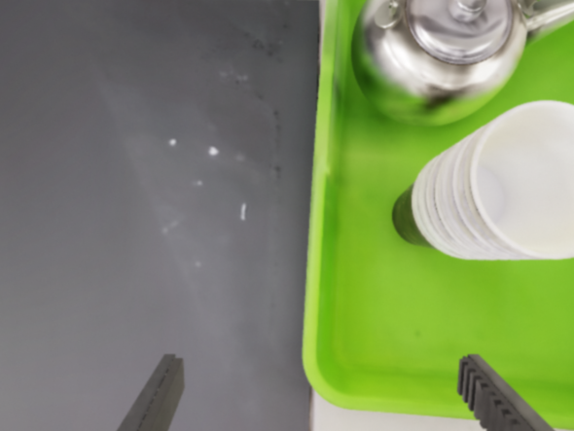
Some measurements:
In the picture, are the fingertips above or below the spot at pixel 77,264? below
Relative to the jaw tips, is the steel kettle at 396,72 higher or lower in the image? higher
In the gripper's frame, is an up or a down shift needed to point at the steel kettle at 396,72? up
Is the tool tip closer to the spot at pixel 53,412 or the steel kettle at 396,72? the steel kettle at 396,72
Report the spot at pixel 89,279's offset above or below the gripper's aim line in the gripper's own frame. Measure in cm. 4.1 cm down
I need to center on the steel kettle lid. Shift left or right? right
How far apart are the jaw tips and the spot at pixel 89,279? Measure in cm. approx. 28.0 cm
